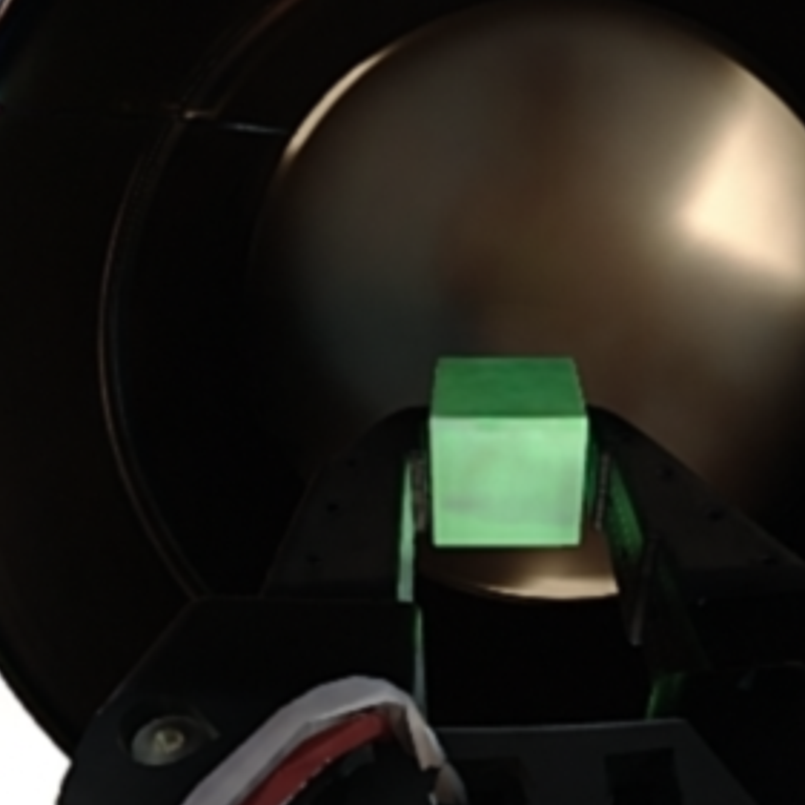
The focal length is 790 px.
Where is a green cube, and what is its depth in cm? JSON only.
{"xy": [534, 416], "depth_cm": 9.9}
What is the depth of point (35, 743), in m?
0.21
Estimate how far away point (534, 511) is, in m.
0.10
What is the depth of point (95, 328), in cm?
11.4
